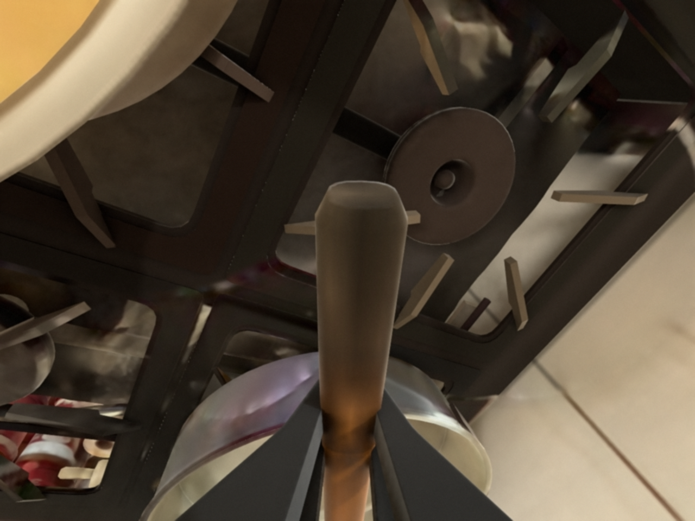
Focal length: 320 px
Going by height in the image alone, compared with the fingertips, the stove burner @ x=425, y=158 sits higher.
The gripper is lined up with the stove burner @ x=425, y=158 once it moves 2.4 inches right and 2.7 inches up.
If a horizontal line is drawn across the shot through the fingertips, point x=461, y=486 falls below it.
